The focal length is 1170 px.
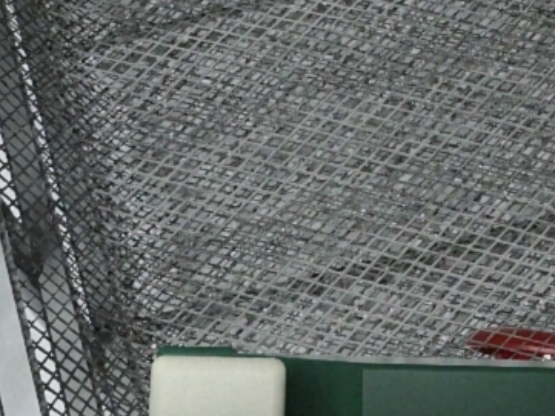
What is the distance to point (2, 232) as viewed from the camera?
8.05 inches

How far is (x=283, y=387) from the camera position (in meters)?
0.091

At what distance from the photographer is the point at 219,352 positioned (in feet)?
0.386

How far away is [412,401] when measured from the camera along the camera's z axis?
0.298ft

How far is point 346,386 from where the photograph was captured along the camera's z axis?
0.304ft

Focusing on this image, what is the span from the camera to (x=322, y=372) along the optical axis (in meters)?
0.096

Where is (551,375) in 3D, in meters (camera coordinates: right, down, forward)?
(0.022, 0.013, 0.092)

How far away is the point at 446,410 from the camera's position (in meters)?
0.091

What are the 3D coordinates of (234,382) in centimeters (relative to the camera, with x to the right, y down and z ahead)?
(-0.3, 1.4, 9.1)

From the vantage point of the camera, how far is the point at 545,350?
24.8 centimetres

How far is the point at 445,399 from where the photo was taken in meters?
0.091
